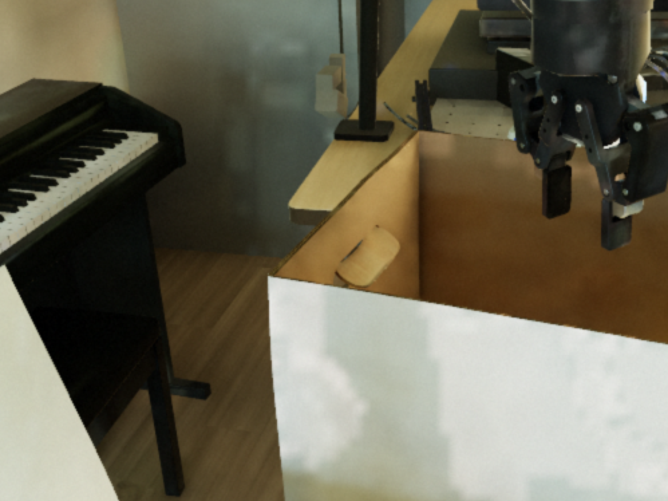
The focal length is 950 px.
camera range to point (133, 469): 218 cm
distance camera to point (109, 434): 231 cm
nearer to lens (point (364, 299) / point (78, 362)): point (364, 299)
straight-line distance point (415, 213) to point (647, 414): 39 cm
point (158, 161) ↔ point (109, 434) distance: 72 cm
less depth (point (158, 161) vs point (415, 213)): point (415, 213)
point (647, 414) depth estimate: 56 cm
Euclidean distance point (78, 362) to point (133, 469): 51 cm
